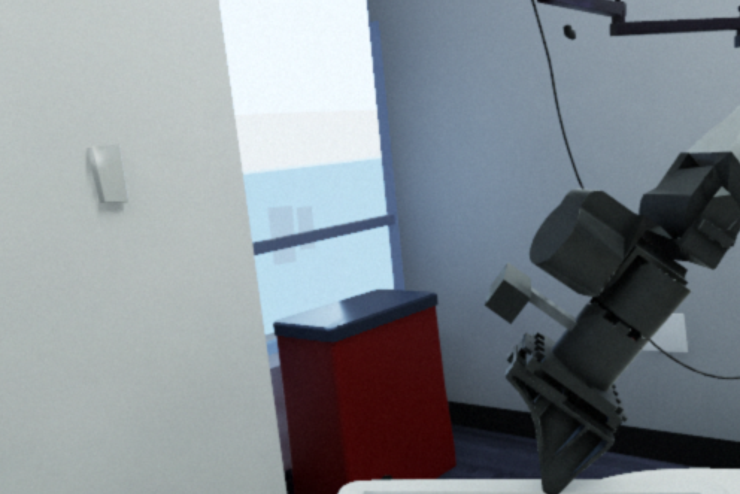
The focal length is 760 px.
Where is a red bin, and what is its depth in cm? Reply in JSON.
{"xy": [384, 427], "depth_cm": 235.2}
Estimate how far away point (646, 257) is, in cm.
56.8
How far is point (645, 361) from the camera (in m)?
2.484
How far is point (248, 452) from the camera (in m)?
1.866
